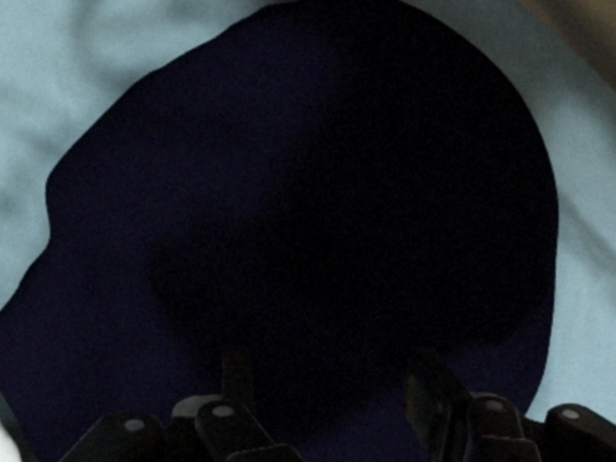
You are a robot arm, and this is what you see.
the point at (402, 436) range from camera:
20.6cm
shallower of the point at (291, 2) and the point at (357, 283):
the point at (357, 283)
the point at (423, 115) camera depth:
19.8cm
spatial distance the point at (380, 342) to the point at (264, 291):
4.6cm
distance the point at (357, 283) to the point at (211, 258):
4.7cm
